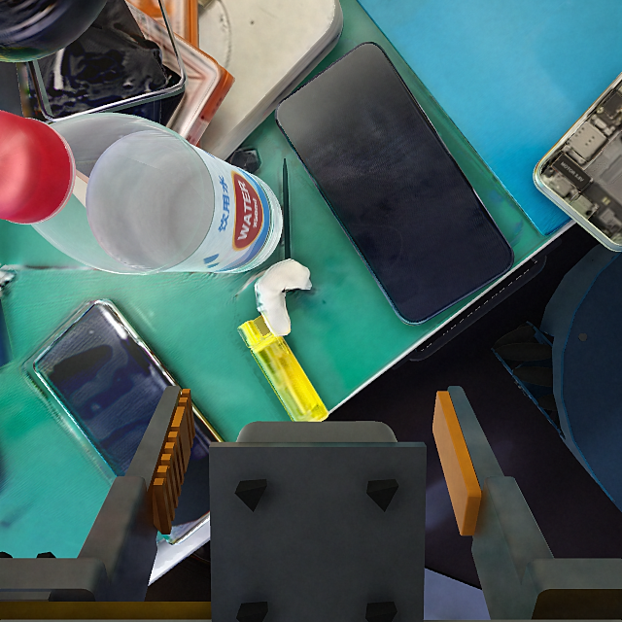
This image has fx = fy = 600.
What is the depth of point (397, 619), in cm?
7.7
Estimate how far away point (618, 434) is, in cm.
88.6
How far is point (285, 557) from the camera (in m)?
0.08
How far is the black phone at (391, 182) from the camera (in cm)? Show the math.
Actual size ≈ 16.3 cm
Edges: (320, 71), (465, 298)
Size in the image = sqrt((465 - 320)^2 + (298 - 71)^2) = 269 px
Depth = focal length * actual size / size in the image = 600 * 16.3 / 269 = 36.4 cm
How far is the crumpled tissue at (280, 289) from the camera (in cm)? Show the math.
Actual size ≈ 4.3 cm
Edges: (265, 322), (294, 260)
Size in the image = sqrt((294 - 265)^2 + (322 - 260)^2) = 68 px
Depth = focal length * actual size / size in the image = 600 * 4.3 / 68 = 37.9 cm
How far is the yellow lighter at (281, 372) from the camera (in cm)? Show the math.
Actual size ≈ 2.3 cm
Edges: (268, 381), (298, 362)
Size in the image = sqrt((298 - 268)^2 + (381 - 362)^2) = 36 px
Depth = focal length * actual size / size in the image = 600 * 2.3 / 36 = 38.3 cm
